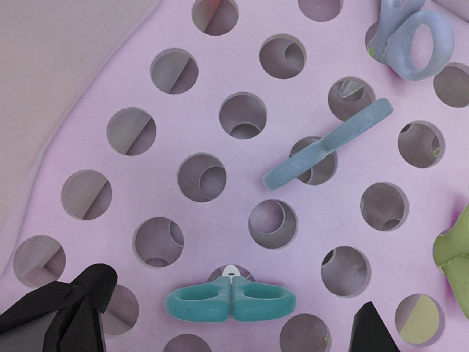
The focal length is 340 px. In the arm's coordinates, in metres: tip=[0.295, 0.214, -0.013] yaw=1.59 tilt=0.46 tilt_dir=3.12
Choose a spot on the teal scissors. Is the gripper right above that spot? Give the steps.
Teal scissors: pixel (266, 298)
Spot straight below the gripper: (233, 305)
Offset right in the image ≈ 0.016 m
Offset up in the image ≈ -0.004 m
Image right, in the arm's axes = (cos(yaw), sin(yaw)) = (cos(1.59), sin(1.59)) = (-0.019, 1.000)
Image up, in the arm's axes = (-sin(yaw), cos(yaw)) = (-1.000, -0.019)
Move = offset right * image right + offset up * image up = 0.016 * (-0.019, 1.000) + (-0.004) * (-1.000, -0.019) = (0.004, 0.016) m
Target = tip + move = (0.295, 0.214) + (0.004, 0.016) = (0.299, 0.230) m
Length of the move = sqrt(0.004^2 + 0.016^2) = 0.016 m
Lined up (within 0.02 m)? 0.016 < 0.02, so yes
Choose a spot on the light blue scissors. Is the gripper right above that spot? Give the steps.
Light blue scissors: pixel (391, 29)
Spot straight below the gripper: (233, 305)
Offset right in the image ≈ 0.082 m
Offset up in the image ≈ 0.129 m
Image right, in the arm's axes = (cos(yaw), sin(yaw)) = (cos(1.59), sin(1.59)) = (-0.019, 1.000)
Image up, in the arm's axes = (-sin(yaw), cos(yaw)) = (-1.000, -0.019)
Move = offset right * image right + offset up * image up = 0.082 * (-0.019, 1.000) + 0.129 * (-1.000, -0.019) = (-0.131, 0.080) m
Target = tip + move = (0.295, 0.214) + (-0.131, 0.080) = (0.164, 0.294) m
Length of the move = sqrt((-0.131)^2 + 0.080^2) = 0.153 m
Lined up (within 0.02 m)? 0.153 >= 0.02, so no
